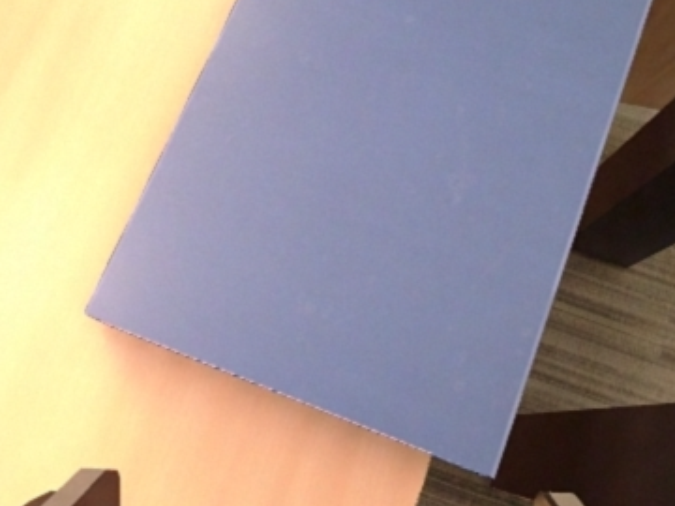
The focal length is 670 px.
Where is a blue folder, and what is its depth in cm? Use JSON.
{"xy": [486, 98], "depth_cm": 39.6}
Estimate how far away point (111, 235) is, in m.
0.41
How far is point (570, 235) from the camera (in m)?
0.38
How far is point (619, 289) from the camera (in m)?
1.35
